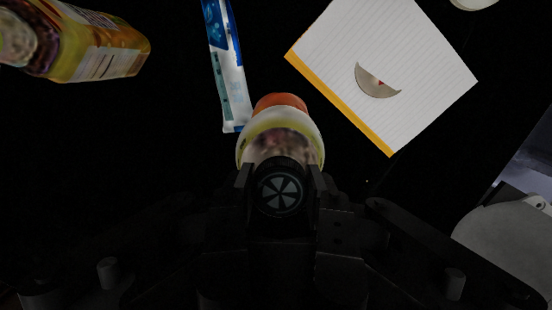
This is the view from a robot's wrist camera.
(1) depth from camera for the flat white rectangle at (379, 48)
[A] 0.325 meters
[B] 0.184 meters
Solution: A
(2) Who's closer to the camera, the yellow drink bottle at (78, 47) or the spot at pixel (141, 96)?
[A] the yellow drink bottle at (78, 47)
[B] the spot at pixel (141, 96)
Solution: A
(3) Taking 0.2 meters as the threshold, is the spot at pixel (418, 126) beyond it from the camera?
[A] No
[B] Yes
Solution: B
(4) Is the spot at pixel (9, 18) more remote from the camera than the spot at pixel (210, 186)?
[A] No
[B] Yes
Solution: A
